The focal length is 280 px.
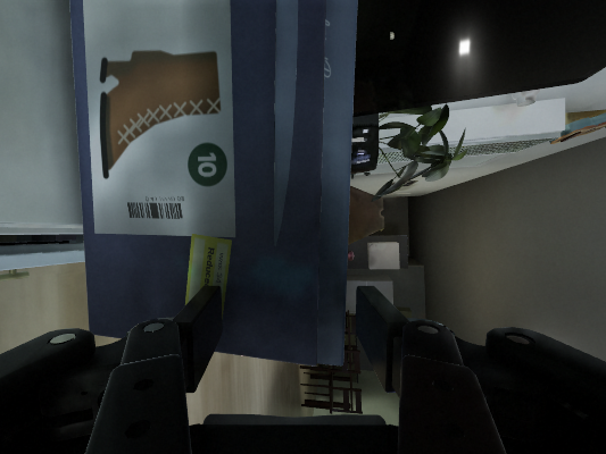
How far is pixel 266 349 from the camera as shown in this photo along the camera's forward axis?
0.413 ft

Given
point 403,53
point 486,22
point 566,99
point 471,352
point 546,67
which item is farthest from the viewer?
point 566,99

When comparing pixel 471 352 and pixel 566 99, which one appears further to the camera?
pixel 566 99

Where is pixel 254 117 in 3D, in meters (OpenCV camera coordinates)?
(-0.021, -0.046, 0.117)

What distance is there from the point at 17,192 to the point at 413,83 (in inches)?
23.80

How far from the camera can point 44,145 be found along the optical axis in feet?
0.39

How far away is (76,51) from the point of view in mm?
126

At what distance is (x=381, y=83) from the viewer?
21.12 inches

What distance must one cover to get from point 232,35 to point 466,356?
0.14 meters

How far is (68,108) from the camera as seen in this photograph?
131mm

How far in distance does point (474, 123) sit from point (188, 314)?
163.3 cm

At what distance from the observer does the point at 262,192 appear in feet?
0.39

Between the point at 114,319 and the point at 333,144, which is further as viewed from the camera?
the point at 114,319

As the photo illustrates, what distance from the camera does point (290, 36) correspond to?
112 mm

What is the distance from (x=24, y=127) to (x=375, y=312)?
0.16 metres

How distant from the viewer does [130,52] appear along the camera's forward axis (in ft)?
0.40

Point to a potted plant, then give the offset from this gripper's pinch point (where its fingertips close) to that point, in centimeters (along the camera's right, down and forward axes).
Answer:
(370, 157), offset (19.5, -23.5, 70.8)

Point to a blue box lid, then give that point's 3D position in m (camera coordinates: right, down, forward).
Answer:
[337,195], at (0.013, -0.013, 0.119)

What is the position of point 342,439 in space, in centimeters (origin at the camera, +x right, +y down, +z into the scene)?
(0.6, 3.1, 4.2)
